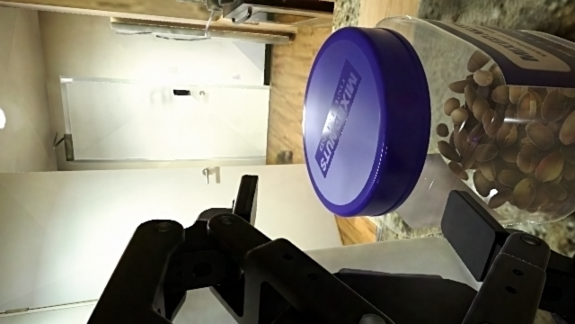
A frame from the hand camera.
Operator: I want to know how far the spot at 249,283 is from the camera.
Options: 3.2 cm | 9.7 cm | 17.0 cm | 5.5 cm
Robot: 9.7 cm
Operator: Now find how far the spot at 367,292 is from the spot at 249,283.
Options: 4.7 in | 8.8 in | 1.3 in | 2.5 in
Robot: 1.3 in
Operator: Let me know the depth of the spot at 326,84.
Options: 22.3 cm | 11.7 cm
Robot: 22.3 cm
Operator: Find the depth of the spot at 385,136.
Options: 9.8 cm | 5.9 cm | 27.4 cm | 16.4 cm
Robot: 16.4 cm
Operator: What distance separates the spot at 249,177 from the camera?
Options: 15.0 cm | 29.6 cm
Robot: 15.0 cm
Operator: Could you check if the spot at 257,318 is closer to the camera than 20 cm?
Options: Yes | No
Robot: Yes
